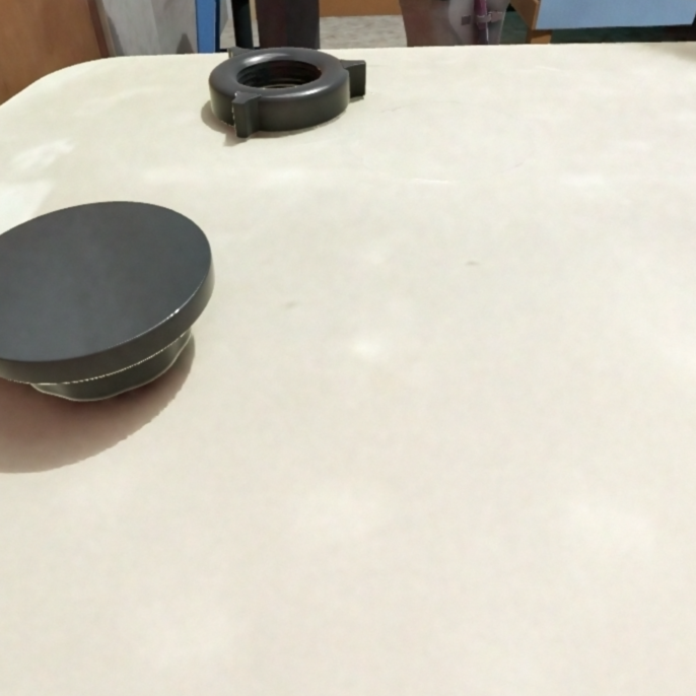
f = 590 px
> Estimate depth: the black ring nut @ (x=343, y=77).
213 millimetres
> closer to camera: the dark round cap @ (x=61, y=284) or the spot at (x=123, y=670)?
the spot at (x=123, y=670)
> Which of these two is further from the camera: the spot at (x=369, y=64), the spot at (x=466, y=550)?
the spot at (x=369, y=64)
> How far is the spot at (x=72, y=614) from me, looking through this camera?
91 millimetres
